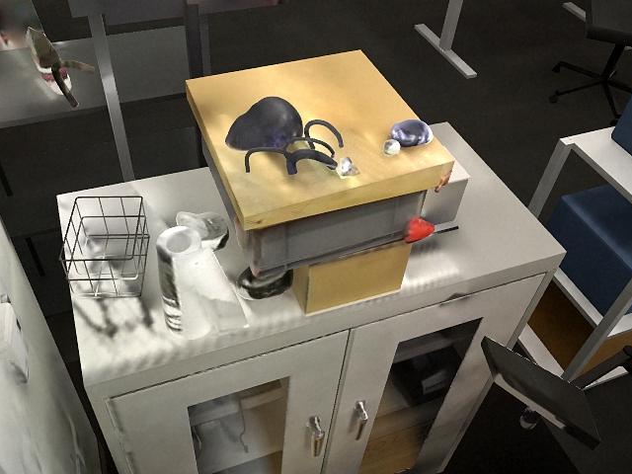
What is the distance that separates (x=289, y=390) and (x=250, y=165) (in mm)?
501

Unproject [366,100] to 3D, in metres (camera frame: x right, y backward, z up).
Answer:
(0.082, -0.951, 0.221)

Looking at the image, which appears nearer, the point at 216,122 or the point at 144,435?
the point at 216,122

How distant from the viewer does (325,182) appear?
820 mm

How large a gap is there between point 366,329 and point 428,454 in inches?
33.00

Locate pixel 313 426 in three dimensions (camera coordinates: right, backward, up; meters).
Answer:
(-0.005, -1.255, -0.403)

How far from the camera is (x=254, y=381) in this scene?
1.063 meters

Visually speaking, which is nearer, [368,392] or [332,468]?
[368,392]

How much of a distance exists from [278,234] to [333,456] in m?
0.841

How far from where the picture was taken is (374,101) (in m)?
0.950

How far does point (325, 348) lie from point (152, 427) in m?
0.339

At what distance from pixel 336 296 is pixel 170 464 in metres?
0.509

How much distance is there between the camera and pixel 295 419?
123.7 centimetres

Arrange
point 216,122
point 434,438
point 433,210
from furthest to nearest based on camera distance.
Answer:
1. point 434,438
2. point 433,210
3. point 216,122

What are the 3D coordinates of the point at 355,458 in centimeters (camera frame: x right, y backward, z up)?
(10.1, -153.4, -57.7)

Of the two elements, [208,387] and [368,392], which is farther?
[368,392]

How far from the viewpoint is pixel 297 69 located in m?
1.008

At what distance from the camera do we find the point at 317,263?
92.1 centimetres

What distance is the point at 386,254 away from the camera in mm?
967

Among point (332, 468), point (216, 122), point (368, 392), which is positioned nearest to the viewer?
point (216, 122)

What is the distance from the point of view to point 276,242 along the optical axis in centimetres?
84.9

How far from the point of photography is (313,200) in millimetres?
802

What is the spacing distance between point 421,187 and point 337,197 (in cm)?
13.6
